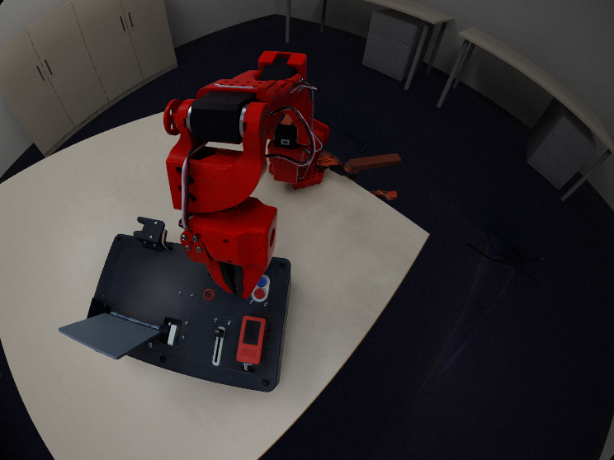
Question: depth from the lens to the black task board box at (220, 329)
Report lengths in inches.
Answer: about 9.9 inches

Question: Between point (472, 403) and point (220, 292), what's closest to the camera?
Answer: point (220, 292)

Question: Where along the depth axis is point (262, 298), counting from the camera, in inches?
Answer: about 11.0 inches

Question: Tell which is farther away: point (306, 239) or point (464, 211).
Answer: point (464, 211)

